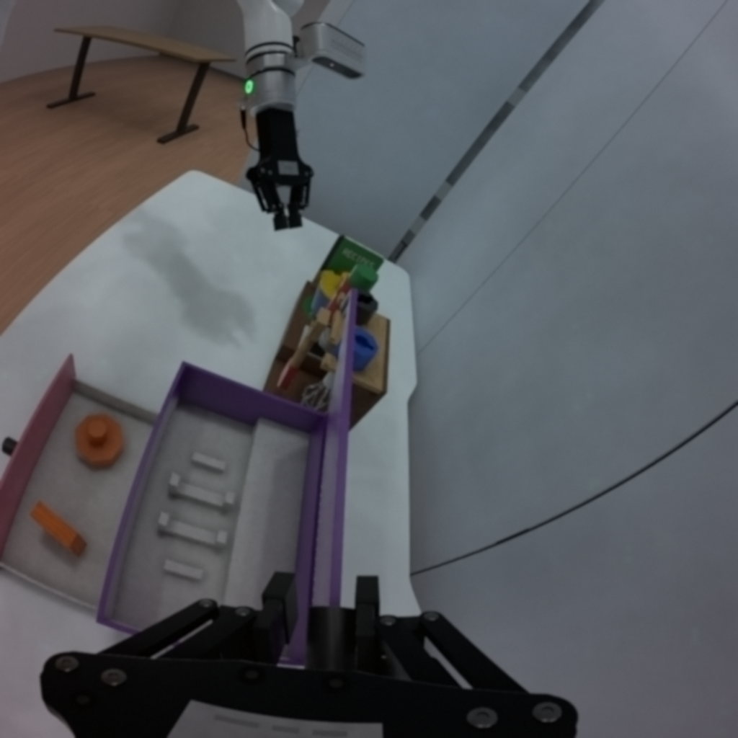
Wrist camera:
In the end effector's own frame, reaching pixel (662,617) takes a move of 22.4 centimetres to the right, 10.0 centimetres down and 7.1 centimetres forward.
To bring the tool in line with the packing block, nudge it left.
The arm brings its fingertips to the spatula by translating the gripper 4.5 centimetres to the left, 13.0 centimetres up and 25.6 centimetres forward.
